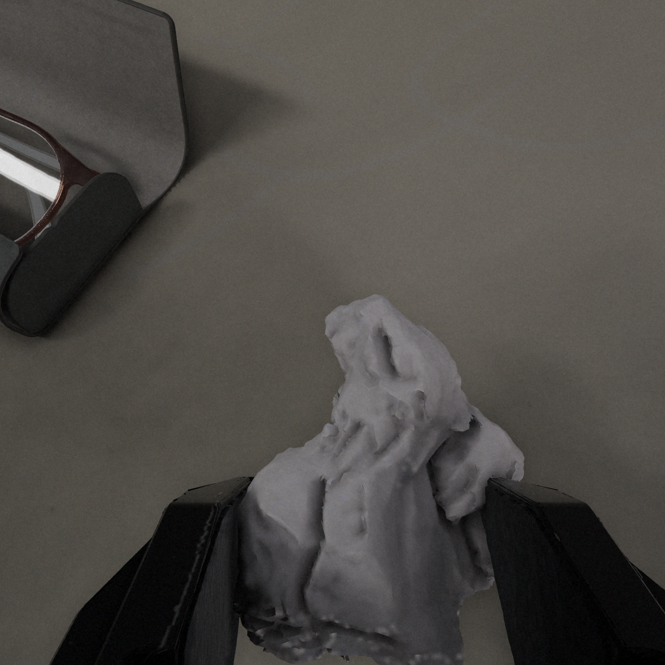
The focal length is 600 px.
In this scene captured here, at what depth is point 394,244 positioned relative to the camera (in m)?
0.20

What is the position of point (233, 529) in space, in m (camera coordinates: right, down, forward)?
(-0.015, 0.029, 0.089)

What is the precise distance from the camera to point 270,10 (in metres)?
0.26

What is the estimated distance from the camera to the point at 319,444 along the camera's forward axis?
0.315 ft

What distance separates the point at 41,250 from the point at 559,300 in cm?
16.0

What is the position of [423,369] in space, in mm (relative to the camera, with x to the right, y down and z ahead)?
(15, 6, 97)

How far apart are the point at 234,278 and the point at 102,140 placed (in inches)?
3.20

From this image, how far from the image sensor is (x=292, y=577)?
0.08 metres

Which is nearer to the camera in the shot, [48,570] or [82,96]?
[48,570]

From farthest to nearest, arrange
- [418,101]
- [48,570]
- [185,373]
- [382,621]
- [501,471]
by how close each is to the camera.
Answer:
[418,101]
[185,373]
[48,570]
[501,471]
[382,621]

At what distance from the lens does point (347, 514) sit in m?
0.09

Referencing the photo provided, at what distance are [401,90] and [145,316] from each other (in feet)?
0.44

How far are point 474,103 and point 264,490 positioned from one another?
197 mm

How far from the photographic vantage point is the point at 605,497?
0.16 metres

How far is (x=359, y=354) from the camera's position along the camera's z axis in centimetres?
10.1

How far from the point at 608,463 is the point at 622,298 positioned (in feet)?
0.18

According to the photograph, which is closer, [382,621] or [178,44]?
[382,621]

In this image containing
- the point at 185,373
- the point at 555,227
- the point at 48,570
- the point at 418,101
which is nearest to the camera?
the point at 48,570

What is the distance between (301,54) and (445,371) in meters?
0.20

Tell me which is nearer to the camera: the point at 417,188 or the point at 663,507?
the point at 663,507

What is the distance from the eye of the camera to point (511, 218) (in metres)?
0.21

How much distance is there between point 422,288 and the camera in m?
0.20

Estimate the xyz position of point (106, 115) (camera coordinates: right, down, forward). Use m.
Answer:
(-0.084, -0.081, 0.223)
